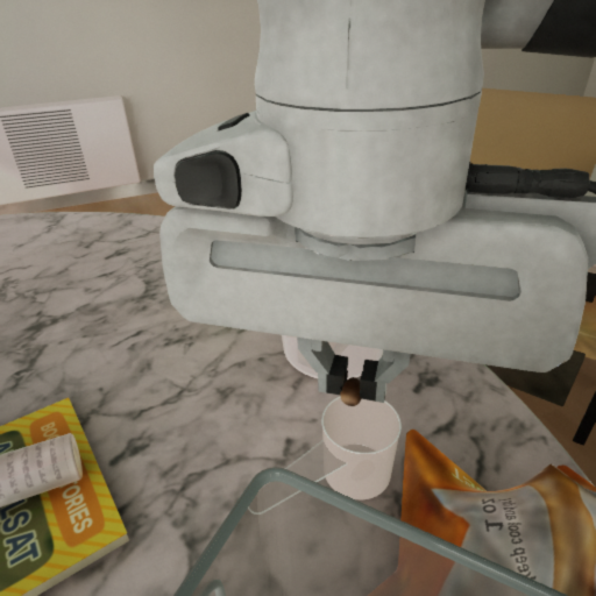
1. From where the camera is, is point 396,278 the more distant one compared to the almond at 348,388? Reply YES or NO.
NO.
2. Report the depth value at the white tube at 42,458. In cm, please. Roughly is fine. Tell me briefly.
Approximately 27 cm.
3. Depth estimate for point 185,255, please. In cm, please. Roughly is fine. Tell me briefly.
Its depth is about 23 cm.
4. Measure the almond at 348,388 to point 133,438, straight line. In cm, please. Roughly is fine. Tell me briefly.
It's about 16 cm.
